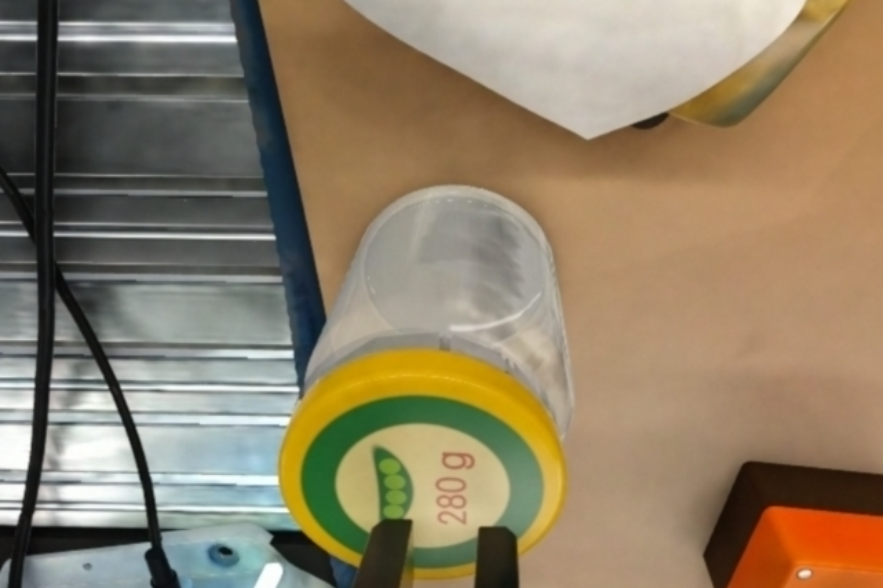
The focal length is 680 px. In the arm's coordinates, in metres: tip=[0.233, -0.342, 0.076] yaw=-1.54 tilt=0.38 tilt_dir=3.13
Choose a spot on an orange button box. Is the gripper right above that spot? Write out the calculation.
Orange button box: at (796, 530)
Spot straight below the gripper: (443, 523)
Error right in the image ≈ 0.144 m
Error up in the image ≈ -0.091 m
Image right, in the arm's axes = (cos(yaw), sin(yaw)) = (cos(-1.54), sin(-1.54)) = (0.031, -1.000)
Image up, in the arm's axes = (-sin(yaw), cos(yaw)) = (1.000, 0.031)
Move = error right × image right + error up × image up = 0.144 × (0.031, -1.000) + (-0.091) × (1.000, 0.031) = (-0.087, -0.147) m
Goal = tip + move = (0.233, -0.342) + (-0.087, -0.147) = (0.146, -0.489) m
Length of the move = √((-0.087)² + (-0.147)²) = 0.171 m
Lined up (within 0.02 m)? 0.171 ≥ 0.02, so no
